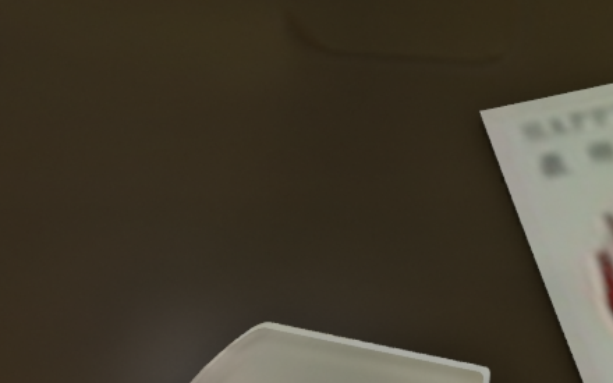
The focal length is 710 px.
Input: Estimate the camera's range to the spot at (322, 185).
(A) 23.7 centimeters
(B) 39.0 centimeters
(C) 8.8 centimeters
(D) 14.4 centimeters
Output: D
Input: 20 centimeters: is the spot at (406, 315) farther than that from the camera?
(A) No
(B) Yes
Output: A
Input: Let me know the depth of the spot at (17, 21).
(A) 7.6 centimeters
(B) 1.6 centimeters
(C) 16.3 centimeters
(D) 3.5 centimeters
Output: C
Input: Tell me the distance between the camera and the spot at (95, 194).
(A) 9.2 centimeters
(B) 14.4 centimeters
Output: B
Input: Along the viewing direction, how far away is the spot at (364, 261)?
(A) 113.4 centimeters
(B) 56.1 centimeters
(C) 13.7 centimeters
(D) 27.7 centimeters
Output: C
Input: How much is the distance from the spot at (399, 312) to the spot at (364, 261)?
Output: 1.2 centimeters
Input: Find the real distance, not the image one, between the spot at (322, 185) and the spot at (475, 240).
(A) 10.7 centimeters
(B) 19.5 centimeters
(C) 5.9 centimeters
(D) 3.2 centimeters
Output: D
